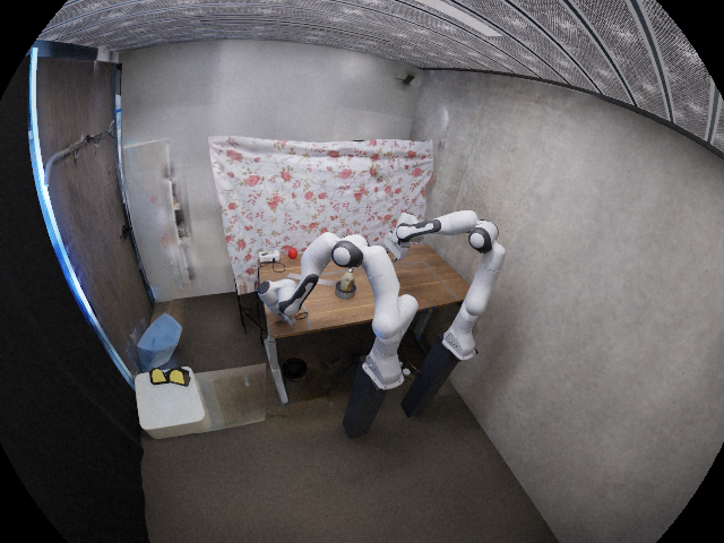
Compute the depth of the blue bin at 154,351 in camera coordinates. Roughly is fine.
5ft

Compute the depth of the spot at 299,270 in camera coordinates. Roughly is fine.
6ft

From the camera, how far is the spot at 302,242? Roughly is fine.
6ft

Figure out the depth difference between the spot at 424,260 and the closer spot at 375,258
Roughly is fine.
4ft

